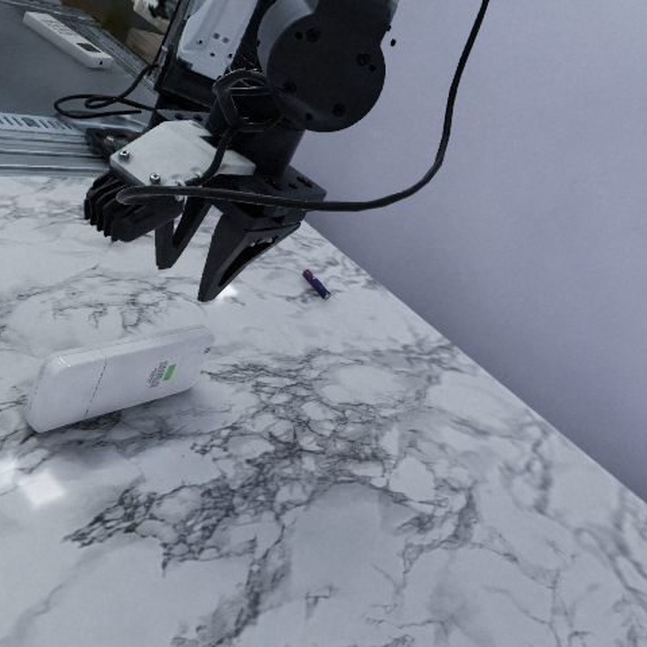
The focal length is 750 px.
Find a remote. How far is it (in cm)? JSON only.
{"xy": [65, 35], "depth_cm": 107.5}
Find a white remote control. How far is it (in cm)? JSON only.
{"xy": [182, 361], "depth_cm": 53.2}
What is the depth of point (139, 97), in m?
1.060
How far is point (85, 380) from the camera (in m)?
0.462
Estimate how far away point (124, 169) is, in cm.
39.2
